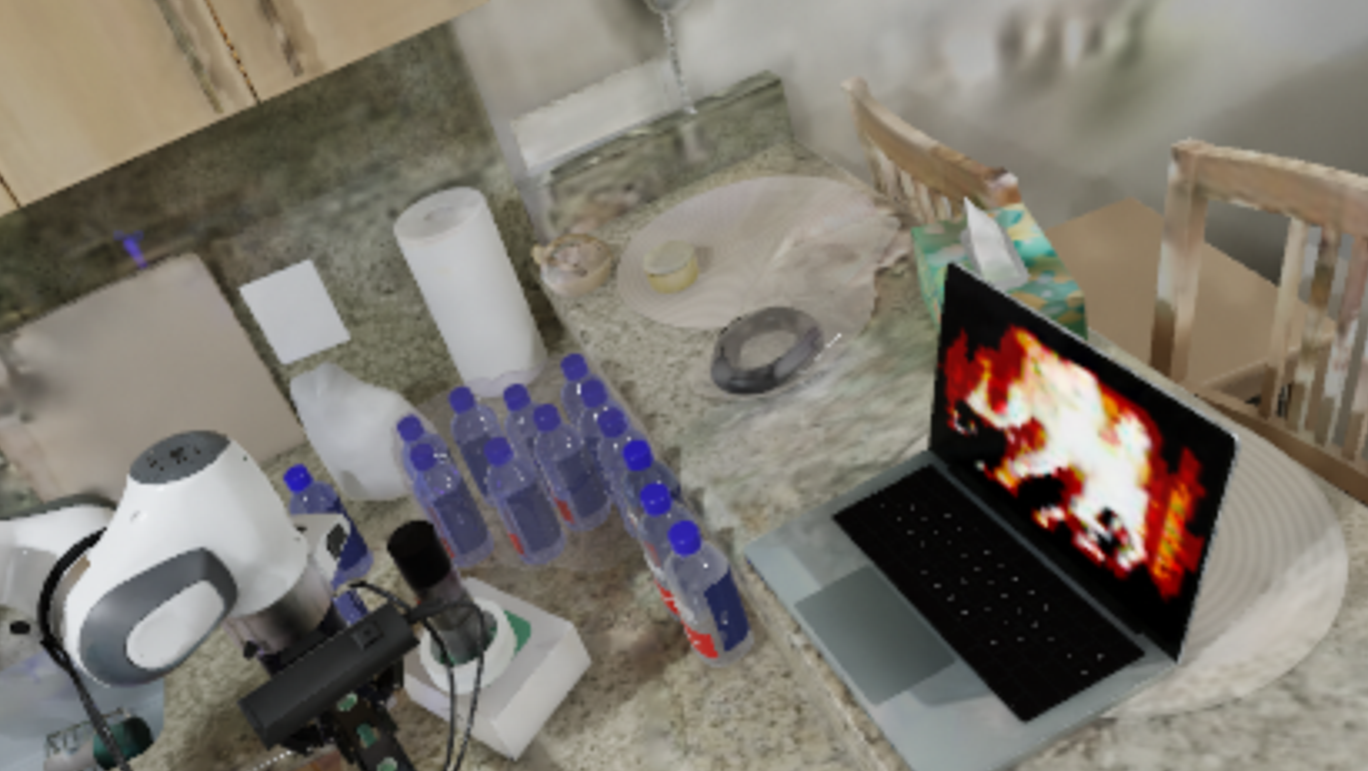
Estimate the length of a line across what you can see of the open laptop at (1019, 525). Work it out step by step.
Physical span ≈ 34.5 cm
Edges: (874, 726), (1132, 370)
Span in pixels = sqrt((1132 - 874)^2 + (726 - 370)^2) = 440 px
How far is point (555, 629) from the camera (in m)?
1.159
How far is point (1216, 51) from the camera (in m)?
1.973
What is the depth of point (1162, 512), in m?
0.819
